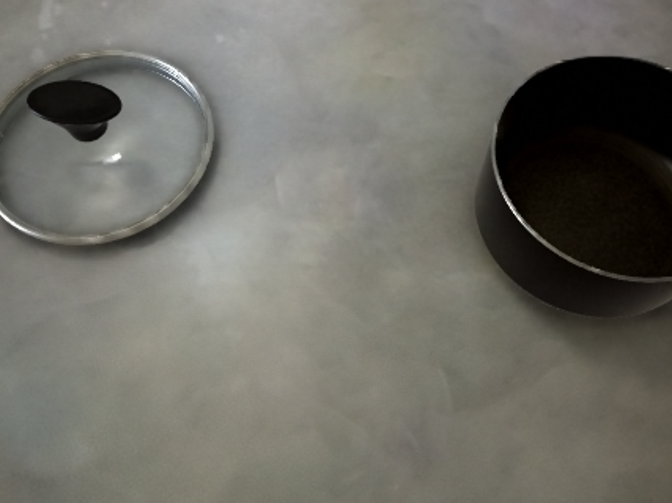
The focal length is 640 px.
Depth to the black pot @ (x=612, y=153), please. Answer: around 18.8in
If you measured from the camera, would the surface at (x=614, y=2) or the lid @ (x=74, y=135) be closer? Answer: the lid @ (x=74, y=135)
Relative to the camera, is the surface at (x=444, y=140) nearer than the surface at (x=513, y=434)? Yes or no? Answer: no
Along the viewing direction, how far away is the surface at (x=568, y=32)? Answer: around 21.0in
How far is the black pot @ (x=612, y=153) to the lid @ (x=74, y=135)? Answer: around 15.5in
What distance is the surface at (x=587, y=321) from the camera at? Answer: around 16.8in
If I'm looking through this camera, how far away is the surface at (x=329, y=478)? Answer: around 15.3in
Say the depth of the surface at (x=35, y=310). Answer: around 17.3in
